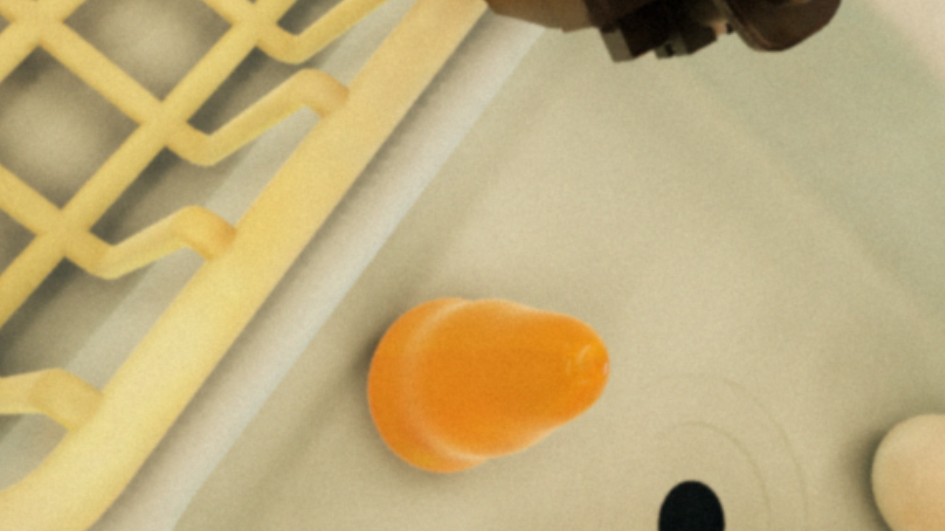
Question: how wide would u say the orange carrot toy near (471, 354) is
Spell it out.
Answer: one inch

